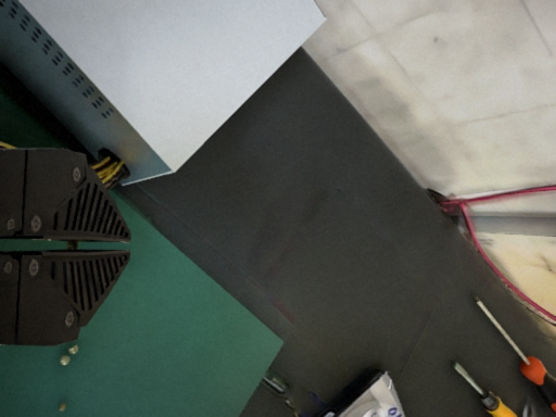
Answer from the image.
- Is the yellow screwdriver at column 495, row 408 left or right of the gripper, and by how much in centimetres?
- Right: 27 centimeters.
- The yellow screwdriver at column 495, row 408: does the gripper go up or down in its camera picture to point straight at it?
- Down.
- how far do I still have to push forward to be even with the yellow screwdriver at column 495, row 408
[centimetres]
- About 30 centimeters.
